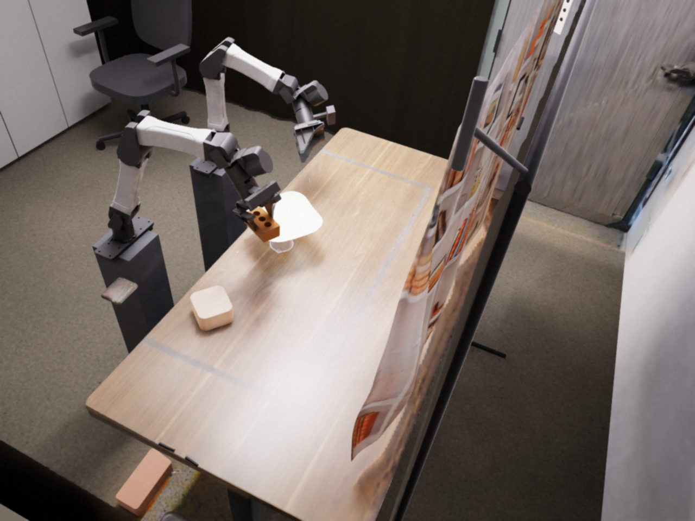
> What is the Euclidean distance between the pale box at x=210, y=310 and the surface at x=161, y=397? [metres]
0.26 meters.
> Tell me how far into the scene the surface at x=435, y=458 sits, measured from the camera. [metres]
2.21 meters.
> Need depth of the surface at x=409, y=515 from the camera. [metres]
2.05 meters.
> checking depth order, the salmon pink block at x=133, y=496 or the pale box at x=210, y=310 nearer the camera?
The pale box.
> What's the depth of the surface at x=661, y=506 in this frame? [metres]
1.69 meters.
